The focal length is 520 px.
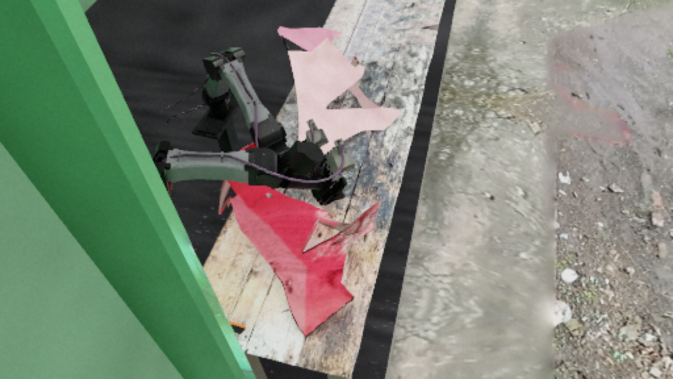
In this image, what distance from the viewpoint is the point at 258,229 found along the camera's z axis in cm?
141.3

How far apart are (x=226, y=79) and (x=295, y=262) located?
52.1 centimetres

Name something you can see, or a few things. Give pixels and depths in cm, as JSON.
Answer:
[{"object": "red plastic fairing", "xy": [313, 290], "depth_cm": 127.9}, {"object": "large red fairing panel", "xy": [317, 76], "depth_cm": 184.7}]

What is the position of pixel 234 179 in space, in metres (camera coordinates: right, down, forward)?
(-0.232, -0.022, 1.181)

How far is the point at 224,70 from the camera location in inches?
54.18

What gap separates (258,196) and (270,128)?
0.780 feet

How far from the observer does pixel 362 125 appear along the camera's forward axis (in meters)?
1.72

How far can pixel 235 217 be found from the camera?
57.34 inches

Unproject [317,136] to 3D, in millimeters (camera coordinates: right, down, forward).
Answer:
(-52, -145, 1406)

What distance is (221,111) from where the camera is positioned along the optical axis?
5.805ft

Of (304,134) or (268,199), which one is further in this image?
(304,134)

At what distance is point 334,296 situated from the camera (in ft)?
4.11

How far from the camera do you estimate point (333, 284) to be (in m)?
1.26

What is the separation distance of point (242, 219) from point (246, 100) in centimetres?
32.8

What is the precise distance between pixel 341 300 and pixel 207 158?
18.06 inches

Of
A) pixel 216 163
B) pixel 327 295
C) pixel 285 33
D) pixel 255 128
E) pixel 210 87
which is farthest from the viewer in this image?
pixel 285 33

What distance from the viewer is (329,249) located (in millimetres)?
1330

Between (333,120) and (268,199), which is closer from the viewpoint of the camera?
(268,199)
